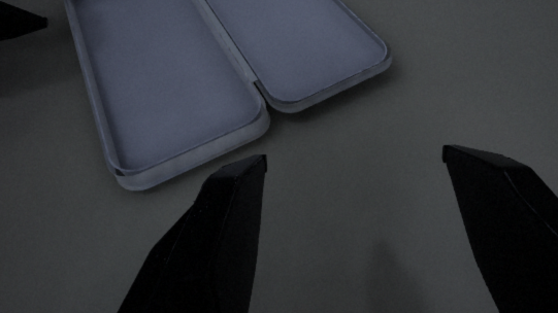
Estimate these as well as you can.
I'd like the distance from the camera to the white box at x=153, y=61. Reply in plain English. The white box appears at a camera distance of 9.6 inches.
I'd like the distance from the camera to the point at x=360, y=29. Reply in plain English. The point at x=360, y=29 appears at a camera distance of 9.7 inches.
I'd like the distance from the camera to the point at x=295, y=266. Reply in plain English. The point at x=295, y=266 appears at a camera distance of 6.4 inches.
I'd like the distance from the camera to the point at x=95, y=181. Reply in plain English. The point at x=95, y=181 appears at a camera distance of 7.5 inches.
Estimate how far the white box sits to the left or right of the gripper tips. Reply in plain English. The side offset from the fingertips to the white box works out to 4.9 inches left.
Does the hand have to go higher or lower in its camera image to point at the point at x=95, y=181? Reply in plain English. To aim directly at the point at x=95, y=181, the end effector must shift, in its own camera frame, down.
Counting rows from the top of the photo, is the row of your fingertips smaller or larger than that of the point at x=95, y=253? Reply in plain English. The row number is smaller for the fingertips.
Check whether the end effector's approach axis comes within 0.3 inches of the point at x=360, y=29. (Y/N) N
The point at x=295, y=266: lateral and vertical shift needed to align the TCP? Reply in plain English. Aligning the claw with the point at x=295, y=266 in the gripper's frame takes 0.9 inches left and 3.0 inches down.
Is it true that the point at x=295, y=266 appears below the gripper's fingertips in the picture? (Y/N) Y.
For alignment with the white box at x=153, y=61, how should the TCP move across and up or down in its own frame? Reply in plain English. The alignment correction needed for the white box at x=153, y=61 in the gripper's frame is 4.9 inches left and 0.7 inches down.
